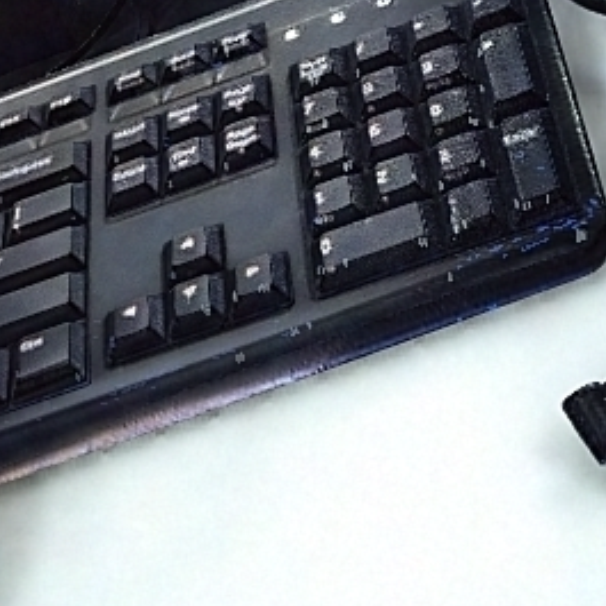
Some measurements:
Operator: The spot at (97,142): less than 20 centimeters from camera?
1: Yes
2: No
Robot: 2
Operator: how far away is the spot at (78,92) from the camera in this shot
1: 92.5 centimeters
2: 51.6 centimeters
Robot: 2
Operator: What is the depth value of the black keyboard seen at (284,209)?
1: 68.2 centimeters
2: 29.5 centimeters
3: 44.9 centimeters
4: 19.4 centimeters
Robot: 3
